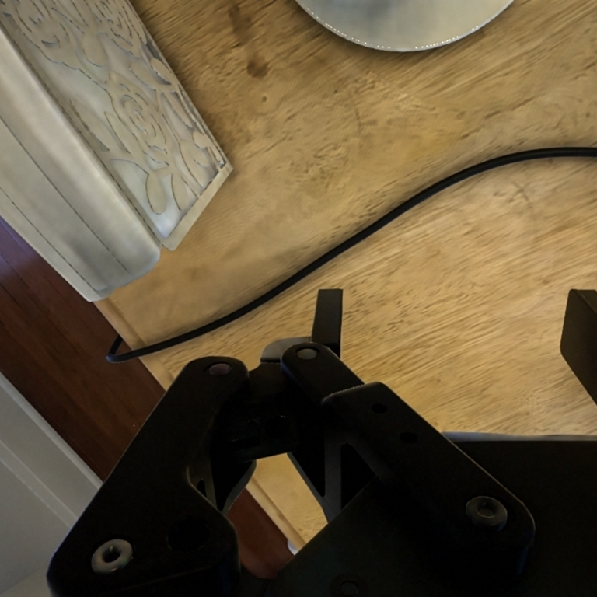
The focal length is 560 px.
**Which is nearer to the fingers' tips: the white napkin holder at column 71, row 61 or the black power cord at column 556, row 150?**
The white napkin holder.

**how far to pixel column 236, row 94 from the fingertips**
24.8 cm.

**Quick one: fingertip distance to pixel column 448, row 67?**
23.4 cm.

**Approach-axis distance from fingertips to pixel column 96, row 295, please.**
5.2 cm.

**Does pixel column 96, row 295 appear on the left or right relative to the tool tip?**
Left.

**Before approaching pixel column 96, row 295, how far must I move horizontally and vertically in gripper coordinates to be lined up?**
13.5 cm to the left / 1.9 cm down.

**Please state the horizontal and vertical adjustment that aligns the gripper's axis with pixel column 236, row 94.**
10.3 cm to the left / 4.9 cm up.

